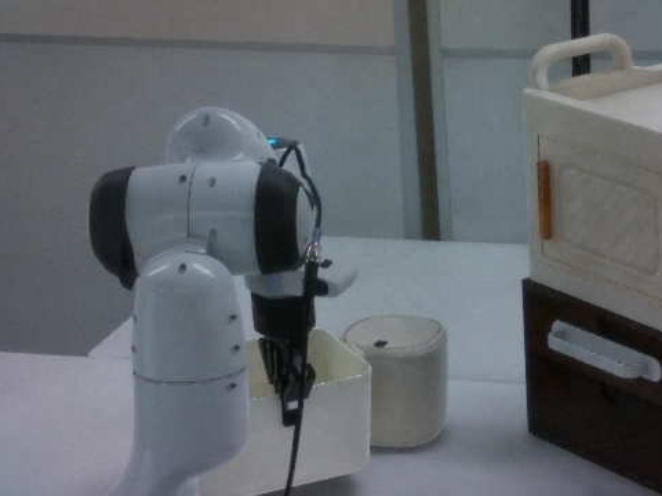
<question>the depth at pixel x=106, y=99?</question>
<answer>Approx. 4.20 meters</answer>
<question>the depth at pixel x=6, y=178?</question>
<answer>Approx. 4.29 meters</answer>
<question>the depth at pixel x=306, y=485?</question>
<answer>Approx. 3.16 meters</answer>
